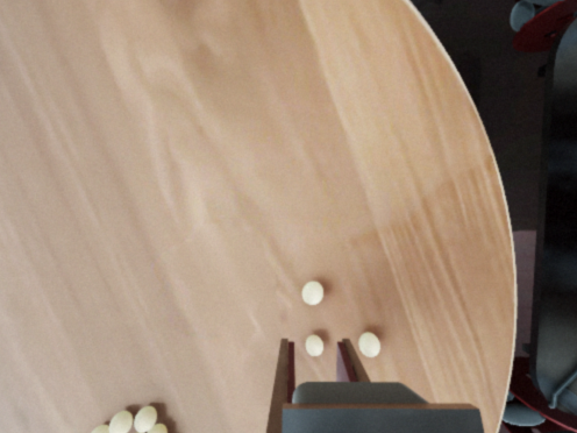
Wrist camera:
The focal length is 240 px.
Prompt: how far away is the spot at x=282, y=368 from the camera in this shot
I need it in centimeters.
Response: 10.0 centimetres

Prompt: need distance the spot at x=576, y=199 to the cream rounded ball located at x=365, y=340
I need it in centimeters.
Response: 36.6 centimetres

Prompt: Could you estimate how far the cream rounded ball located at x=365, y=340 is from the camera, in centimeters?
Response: 15.1 centimetres

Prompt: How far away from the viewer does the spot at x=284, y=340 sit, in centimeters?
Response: 12.0 centimetres

